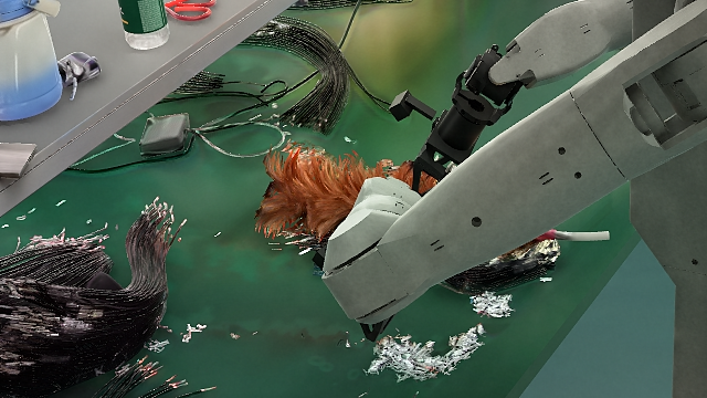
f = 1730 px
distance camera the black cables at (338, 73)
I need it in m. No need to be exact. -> Approximately 3.3 m.
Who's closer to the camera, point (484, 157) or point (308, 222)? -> Point (484, 157).
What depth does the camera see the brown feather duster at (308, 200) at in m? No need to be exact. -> Approximately 2.7 m.
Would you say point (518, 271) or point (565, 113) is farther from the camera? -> Point (518, 271).
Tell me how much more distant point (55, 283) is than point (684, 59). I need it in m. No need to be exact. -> Approximately 0.9 m.
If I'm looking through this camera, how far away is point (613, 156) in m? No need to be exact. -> Approximately 1.8 m.
